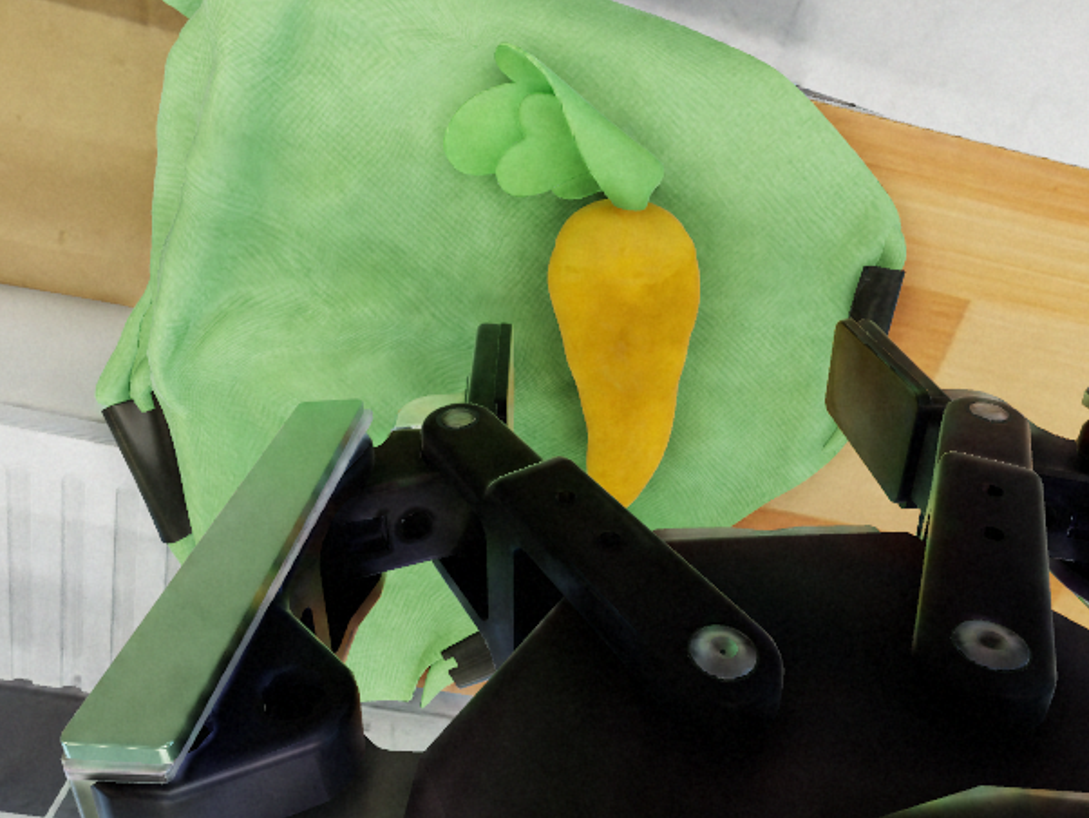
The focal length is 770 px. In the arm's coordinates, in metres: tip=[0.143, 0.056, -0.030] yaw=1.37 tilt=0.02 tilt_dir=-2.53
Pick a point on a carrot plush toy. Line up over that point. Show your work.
Carrot plush toy: pixel (632, 254)
Where the gripper would land: (649, 294)
Error right in the picture ≈ -0.004 m
Error up in the picture ≈ 0.010 m
Picture right, in the arm's axes = (cos(yaw), sin(yaw)) = (cos(1.37), sin(1.37)) = (0.199, 0.980)
Picture up, in the arm's axes = (-sin(yaw), cos(yaw)) = (-0.980, 0.199)
Move = error right · picture right + error up · picture up = -0.004 · (0.199, 0.980) + 0.010 · (-0.980, 0.199) = (-0.011, -0.002) m
Target = tip + move = (0.143, 0.056) + (-0.011, -0.002) = (0.132, 0.054) m
Distance to move = √((-0.011)² + (-0.002)²) = 0.011 m
Lined up before the move (within 0.02 m)? 0.011 < 0.02, so yes
